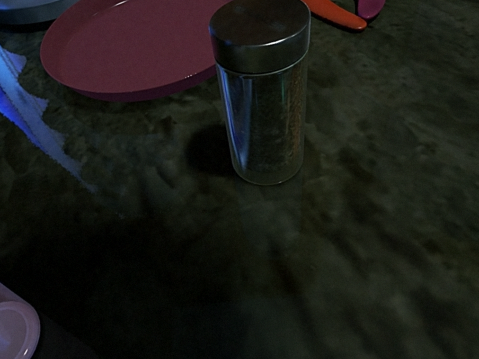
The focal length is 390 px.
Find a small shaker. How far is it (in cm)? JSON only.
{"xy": [268, 110], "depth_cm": 17.9}
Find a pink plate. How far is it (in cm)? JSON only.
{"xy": [153, 51], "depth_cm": 32.7}
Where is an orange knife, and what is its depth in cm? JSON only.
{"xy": [321, 3], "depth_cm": 32.5}
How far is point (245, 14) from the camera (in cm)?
16.9
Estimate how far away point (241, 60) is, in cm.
16.0
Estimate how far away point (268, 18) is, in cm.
16.3
